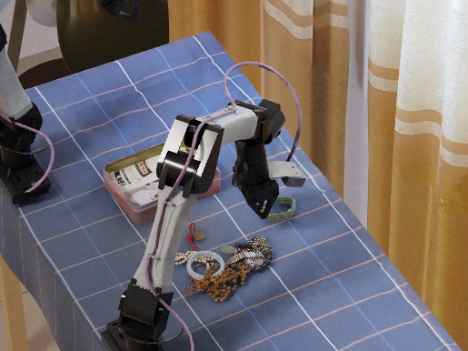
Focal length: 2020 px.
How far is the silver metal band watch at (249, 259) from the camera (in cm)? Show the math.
Actual size: about 8.1 cm
Endpoints: (226, 261), (266, 258)
Size in the image = sqrt((266 - 226)^2 + (261 - 258)^2) = 40 px
Distance from the camera = focal length * actual size / size in the image = 2020 * 8.1 / 40 = 409.1 cm
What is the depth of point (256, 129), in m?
3.90
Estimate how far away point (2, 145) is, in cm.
415.2
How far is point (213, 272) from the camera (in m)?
4.01
